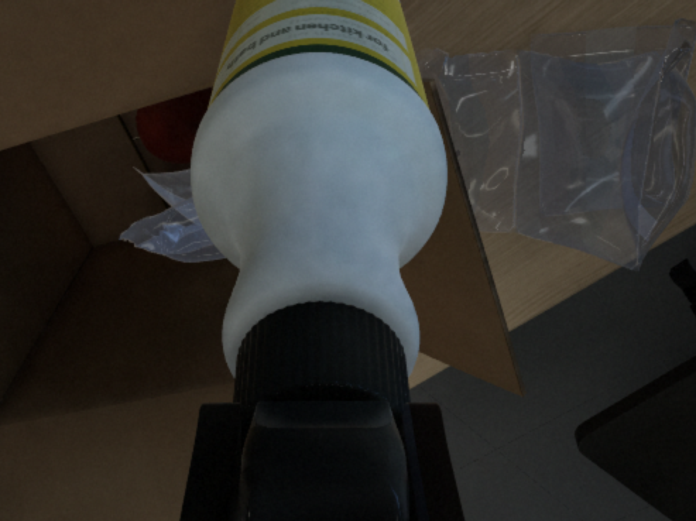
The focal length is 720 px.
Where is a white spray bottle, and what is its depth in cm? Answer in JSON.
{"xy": [322, 92], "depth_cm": 16.9}
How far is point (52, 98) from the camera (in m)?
0.378
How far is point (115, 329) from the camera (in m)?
0.619
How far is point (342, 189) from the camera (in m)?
0.156
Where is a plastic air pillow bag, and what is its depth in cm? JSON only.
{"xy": [585, 102], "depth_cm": 55.9}
